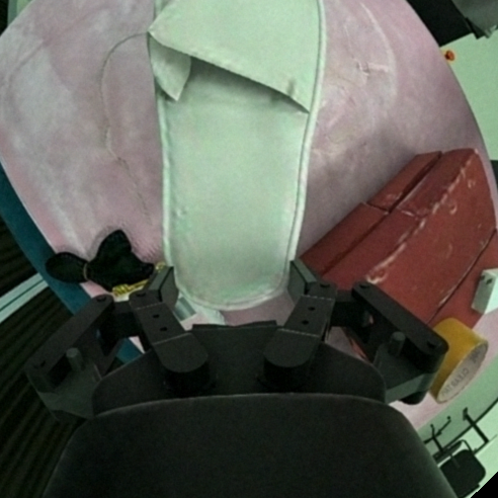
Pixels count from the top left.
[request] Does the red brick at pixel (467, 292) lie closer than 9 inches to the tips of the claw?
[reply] no
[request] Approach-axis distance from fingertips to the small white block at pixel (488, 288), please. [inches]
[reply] The approach-axis offset between the TCP and the small white block at pixel (488, 288) is 0.4 inches.
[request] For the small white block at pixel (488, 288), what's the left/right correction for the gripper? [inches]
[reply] Seen from the wrist camera, the small white block at pixel (488, 288) is offset from the fingertips by 12.1 inches right.
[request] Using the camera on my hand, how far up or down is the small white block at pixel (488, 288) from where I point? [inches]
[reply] To line the gripper up with the small white block at pixel (488, 288) in its own frame, it must move 2.0 inches down.
